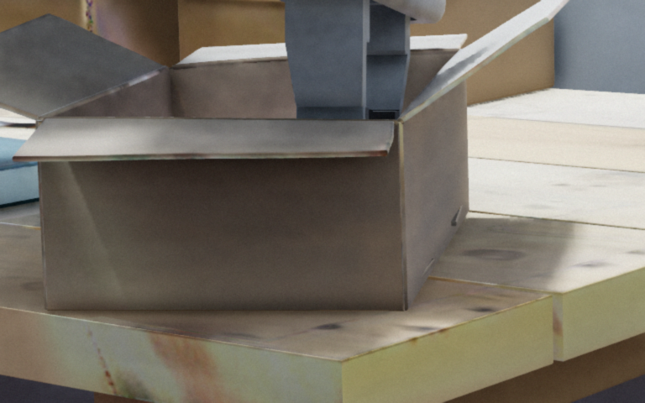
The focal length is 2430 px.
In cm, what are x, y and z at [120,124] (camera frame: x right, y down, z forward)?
(-5.3, -2.0, 64.0)

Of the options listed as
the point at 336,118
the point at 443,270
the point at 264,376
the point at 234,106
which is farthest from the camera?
the point at 234,106

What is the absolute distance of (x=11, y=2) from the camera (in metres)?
1.095

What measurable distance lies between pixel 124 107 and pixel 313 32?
0.116m

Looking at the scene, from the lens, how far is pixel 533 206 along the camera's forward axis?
0.798 meters

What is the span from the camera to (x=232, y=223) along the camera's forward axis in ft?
2.130

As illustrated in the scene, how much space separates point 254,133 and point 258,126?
10 mm

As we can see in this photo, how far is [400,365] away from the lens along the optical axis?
613 mm

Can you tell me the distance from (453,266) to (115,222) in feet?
0.354

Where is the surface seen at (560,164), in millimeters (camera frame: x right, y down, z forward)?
(87, -14, 884)

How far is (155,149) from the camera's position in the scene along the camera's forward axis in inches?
23.89

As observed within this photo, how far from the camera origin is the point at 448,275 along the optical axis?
692 mm

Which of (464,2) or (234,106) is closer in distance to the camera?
(234,106)

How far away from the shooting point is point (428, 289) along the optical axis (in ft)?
2.213

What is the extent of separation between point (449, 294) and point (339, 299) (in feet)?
0.116

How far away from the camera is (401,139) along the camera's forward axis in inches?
25.19

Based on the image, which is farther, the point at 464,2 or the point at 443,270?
the point at 464,2
